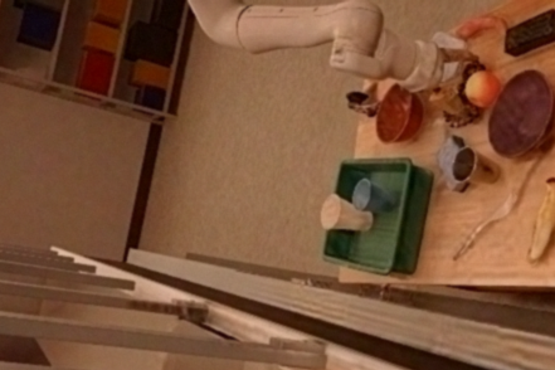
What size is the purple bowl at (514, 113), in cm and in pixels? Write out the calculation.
Physical span ≈ 16.4 cm
Edges: (502, 157), (543, 74)
Span in pixels = √((543 − 502)² + (157 − 74)²) = 93 px
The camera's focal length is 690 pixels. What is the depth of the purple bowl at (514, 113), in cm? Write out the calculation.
Distance = focal length × physical span ÷ span in pixels = 690 × 16.4 ÷ 93 = 121.7 cm
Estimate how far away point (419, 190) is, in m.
1.50
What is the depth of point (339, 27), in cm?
119.7
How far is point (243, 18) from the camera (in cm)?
134.1
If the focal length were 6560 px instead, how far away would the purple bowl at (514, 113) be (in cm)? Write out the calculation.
Distance = focal length × physical span ÷ span in pixels = 6560 × 16.4 ÷ 93 = 1156.8 cm
